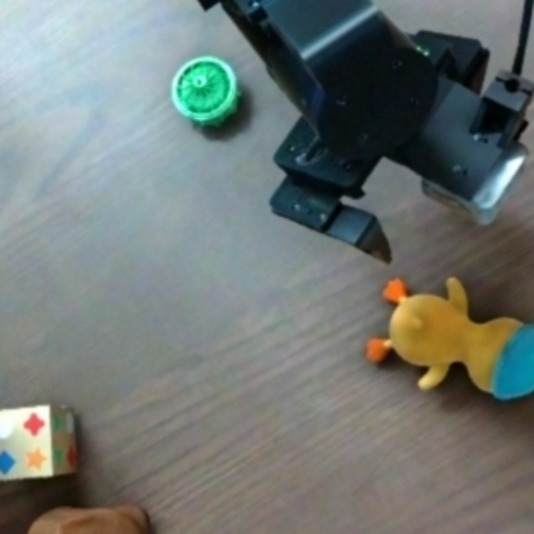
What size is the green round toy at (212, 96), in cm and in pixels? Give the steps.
Actual size: about 5.3 cm
Opposite edges: (182, 66), (230, 114)
Size in the image = sqrt((230 - 182)^2 + (114 - 66)^2) = 68 px
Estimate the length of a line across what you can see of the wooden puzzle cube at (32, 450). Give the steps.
Actual size: about 4.9 cm
Opposite edges: (30, 407), (34, 477)
Size in the image = sqrt((34 - 30)^2 + (477 - 407)^2) = 70 px
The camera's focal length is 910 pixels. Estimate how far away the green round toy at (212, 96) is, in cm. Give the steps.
Distance from the camera = focal length * actual size / size in the image = 910 * 5.3 / 68 = 70.9 cm
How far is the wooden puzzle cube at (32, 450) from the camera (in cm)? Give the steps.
Distance from the camera = focal length * actual size / size in the image = 910 * 4.9 / 70 = 63.7 cm
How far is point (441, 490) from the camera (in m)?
0.63
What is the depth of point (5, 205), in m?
0.76
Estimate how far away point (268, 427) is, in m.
0.67
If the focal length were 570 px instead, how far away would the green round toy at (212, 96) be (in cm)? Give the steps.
Distance from the camera = focal length * actual size / size in the image = 570 * 5.3 / 68 = 44.4 cm
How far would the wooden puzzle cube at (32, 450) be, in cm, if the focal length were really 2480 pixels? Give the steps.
Distance from the camera = focal length * actual size / size in the image = 2480 * 4.9 / 70 = 173.6 cm
